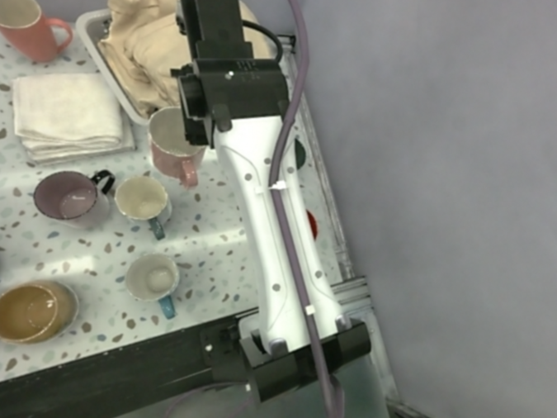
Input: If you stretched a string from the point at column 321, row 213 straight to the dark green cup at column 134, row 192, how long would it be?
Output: 41.0 cm
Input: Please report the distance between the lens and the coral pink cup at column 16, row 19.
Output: 69.5 cm
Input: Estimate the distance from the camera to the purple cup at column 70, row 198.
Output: 65.8 cm
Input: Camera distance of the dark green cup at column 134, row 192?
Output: 63.4 cm
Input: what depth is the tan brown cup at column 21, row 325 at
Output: 57.7 cm
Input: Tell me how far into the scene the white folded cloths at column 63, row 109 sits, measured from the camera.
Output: 67.9 cm
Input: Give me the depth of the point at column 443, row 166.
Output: 44.5 cm
